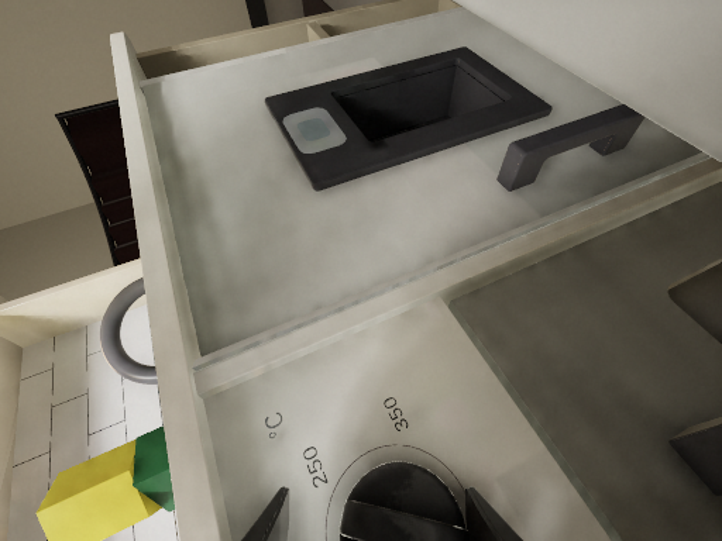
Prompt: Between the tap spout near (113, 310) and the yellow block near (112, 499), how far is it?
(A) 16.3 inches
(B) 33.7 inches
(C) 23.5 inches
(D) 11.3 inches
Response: D

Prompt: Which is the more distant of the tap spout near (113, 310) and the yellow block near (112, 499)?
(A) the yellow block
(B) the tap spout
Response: B

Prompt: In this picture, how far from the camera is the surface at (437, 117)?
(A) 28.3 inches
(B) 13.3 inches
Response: B

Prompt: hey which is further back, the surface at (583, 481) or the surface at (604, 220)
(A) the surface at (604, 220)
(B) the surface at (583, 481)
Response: A

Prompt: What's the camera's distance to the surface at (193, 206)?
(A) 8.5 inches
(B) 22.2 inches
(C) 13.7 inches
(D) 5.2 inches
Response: A

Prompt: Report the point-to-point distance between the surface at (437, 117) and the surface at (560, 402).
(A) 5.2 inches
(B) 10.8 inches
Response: B

